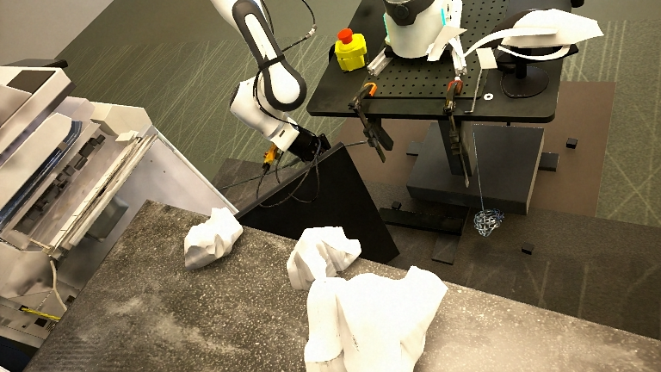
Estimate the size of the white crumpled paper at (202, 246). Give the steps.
Physical span ≈ 12.0 cm
Opposite edges: (185, 263), (234, 217)
Span in pixels = √((234 − 185)² + (263 − 217)²) = 67 px
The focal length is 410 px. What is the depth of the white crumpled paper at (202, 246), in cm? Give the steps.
Depth = focal length × physical span ÷ span in pixels = 410 × 12.0 ÷ 67 = 73.4 cm
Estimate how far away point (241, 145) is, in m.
2.333
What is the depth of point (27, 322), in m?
1.082
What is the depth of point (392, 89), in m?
1.014
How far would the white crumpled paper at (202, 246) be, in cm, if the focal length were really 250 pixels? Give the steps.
Depth = focal length × physical span ÷ span in pixels = 250 × 12.0 ÷ 67 = 44.8 cm
